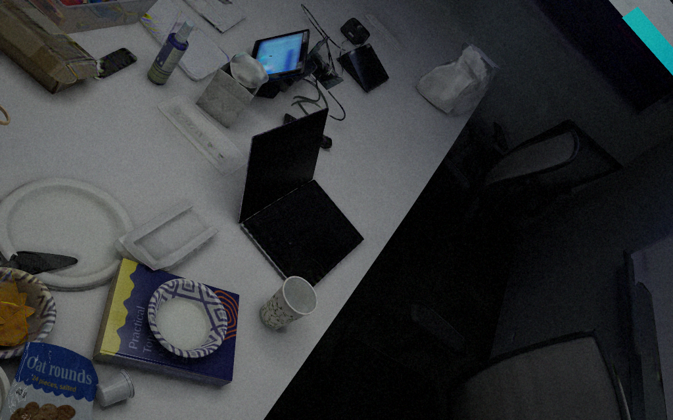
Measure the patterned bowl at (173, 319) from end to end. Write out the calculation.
Actual size ≈ 15.1 cm
Opposite edges: (157, 288), (217, 348)
Apparent size = √((217 - 157)² + (348 - 288)²) = 85 px
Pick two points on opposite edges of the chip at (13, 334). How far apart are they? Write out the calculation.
Actual size ≈ 4.9 cm
Opposite edges: (11, 316), (15, 346)
Apparent size = √((15 - 11)² + (346 - 316)²) = 30 px
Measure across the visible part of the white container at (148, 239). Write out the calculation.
Actual size ≈ 10.5 cm
Opposite edges: (154, 217), (180, 263)
Apparent size = √((180 - 154)² + (263 - 217)²) = 53 px
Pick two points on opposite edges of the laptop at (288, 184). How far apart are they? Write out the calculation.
Actual size ≈ 39.5 cm
Opposite edges: (273, 128), (315, 285)
Apparent size = √((315 - 273)² + (285 - 128)²) = 163 px
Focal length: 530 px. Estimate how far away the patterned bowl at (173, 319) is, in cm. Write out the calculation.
Distance = focal length · actual size / apparent size = 530 · 15.1 / 85 = 94.2 cm
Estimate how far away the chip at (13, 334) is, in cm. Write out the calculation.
Distance = focal length · actual size / apparent size = 530 · 4.9 / 30 = 86.6 cm
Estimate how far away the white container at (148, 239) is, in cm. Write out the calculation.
Distance = focal length · actual size / apparent size = 530 · 10.5 / 53 = 105.0 cm
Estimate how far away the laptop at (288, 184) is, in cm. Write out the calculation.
Distance = focal length · actual size / apparent size = 530 · 39.5 / 163 = 128.4 cm
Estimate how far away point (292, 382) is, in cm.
202.5
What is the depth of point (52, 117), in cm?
110.3
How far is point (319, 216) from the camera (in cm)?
145.4
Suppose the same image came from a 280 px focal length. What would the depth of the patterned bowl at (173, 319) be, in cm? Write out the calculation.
Distance = focal length · actual size / apparent size = 280 · 15.1 / 85 = 49.7 cm
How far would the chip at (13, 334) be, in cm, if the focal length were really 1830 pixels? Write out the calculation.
Distance = focal length · actual size / apparent size = 1830 · 4.9 / 30 = 298.9 cm
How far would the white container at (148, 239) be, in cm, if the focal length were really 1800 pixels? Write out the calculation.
Distance = focal length · actual size / apparent size = 1800 · 10.5 / 53 = 356.6 cm
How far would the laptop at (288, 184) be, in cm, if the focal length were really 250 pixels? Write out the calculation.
Distance = focal length · actual size / apparent size = 250 · 39.5 / 163 = 60.6 cm
